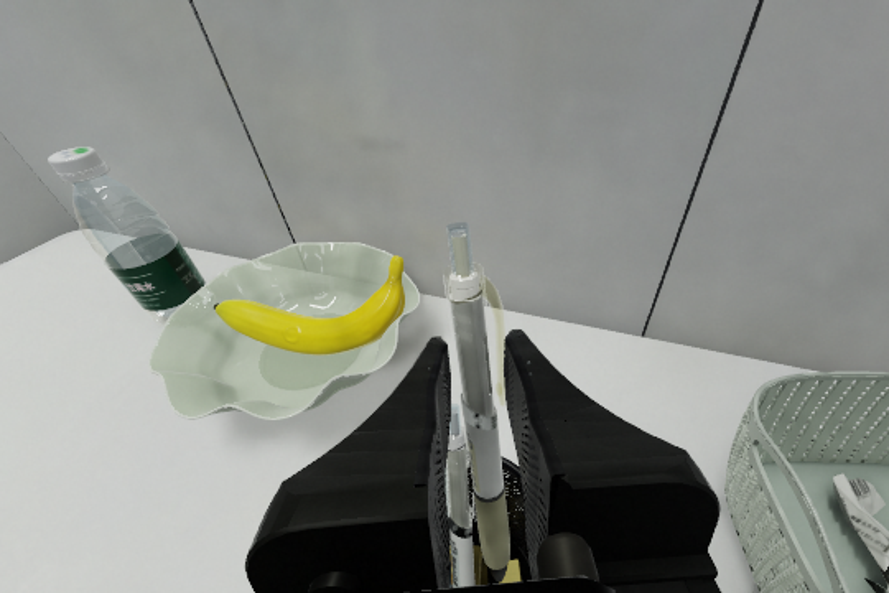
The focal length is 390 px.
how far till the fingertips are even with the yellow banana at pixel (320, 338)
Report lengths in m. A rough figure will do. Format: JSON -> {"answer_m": 0.20}
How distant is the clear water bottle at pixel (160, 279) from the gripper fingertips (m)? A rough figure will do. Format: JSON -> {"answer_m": 0.41}
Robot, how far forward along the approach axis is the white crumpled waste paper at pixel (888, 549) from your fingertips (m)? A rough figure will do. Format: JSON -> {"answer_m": 0.02}
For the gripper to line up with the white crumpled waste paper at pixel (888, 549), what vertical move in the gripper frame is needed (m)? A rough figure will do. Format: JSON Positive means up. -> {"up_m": -0.15}
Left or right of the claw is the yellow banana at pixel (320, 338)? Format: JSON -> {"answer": "left"}
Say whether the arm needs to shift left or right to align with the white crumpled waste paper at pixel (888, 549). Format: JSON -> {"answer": "right"}
